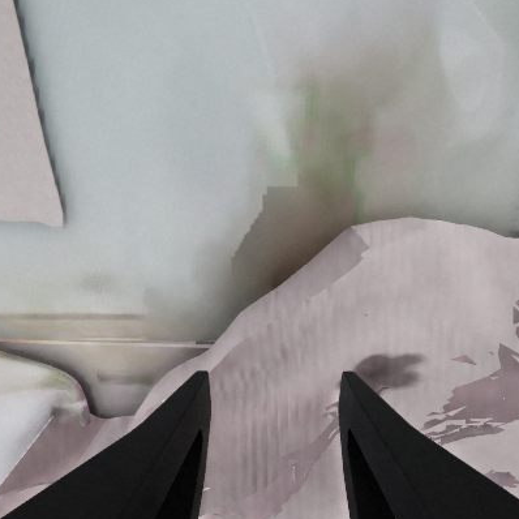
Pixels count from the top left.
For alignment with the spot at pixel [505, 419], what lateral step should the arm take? 0.084m to the right
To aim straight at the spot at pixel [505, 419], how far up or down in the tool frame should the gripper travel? 0.039m down
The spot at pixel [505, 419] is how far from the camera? 0.160m
